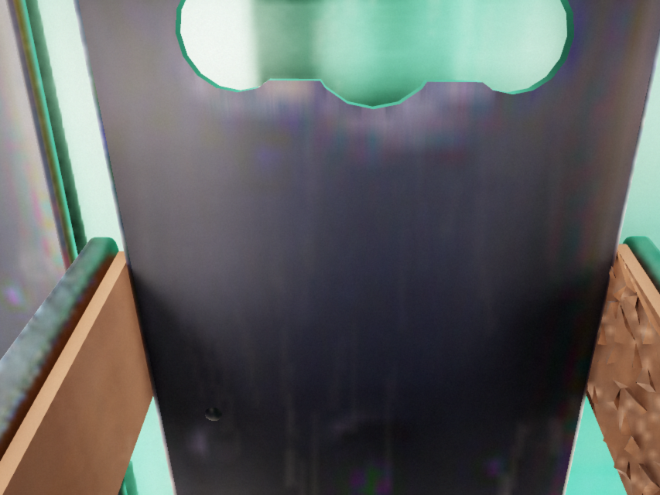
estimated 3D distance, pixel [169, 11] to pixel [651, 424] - 80 mm
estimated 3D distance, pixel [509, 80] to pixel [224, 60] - 59 mm
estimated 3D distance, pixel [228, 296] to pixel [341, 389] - 24 mm
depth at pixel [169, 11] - 63 mm
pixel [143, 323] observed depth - 81 mm
